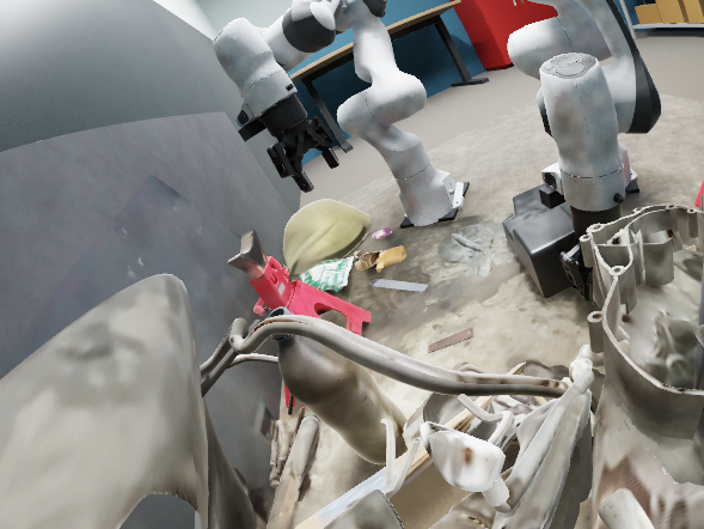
closer to viewer the bent metal tube at (395, 359) vs the red jack stand at (262, 266):
the bent metal tube
which nearer the olive dome at (307, 233) vs the spot at pixel (527, 73):
the spot at pixel (527, 73)
distance from camera to the spot at pixel (487, 257):
25.4 in
sensor-to-spot at pixel (348, 131) distance:
32.6 in
